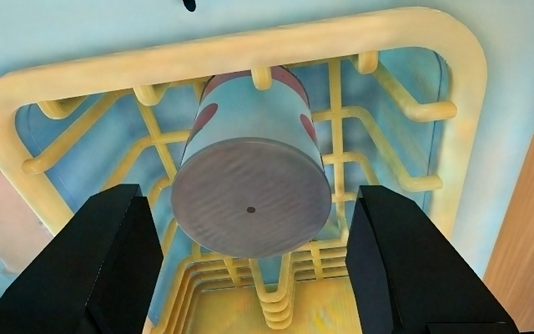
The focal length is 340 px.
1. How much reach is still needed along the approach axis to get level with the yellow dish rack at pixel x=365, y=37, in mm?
11
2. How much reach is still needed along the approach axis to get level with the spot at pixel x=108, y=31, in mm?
17
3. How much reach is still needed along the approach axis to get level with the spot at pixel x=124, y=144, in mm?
61
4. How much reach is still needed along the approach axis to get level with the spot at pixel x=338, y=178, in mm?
63
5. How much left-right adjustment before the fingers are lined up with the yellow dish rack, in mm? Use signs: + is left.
-25
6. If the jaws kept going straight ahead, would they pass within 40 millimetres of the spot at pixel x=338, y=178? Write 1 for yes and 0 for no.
0
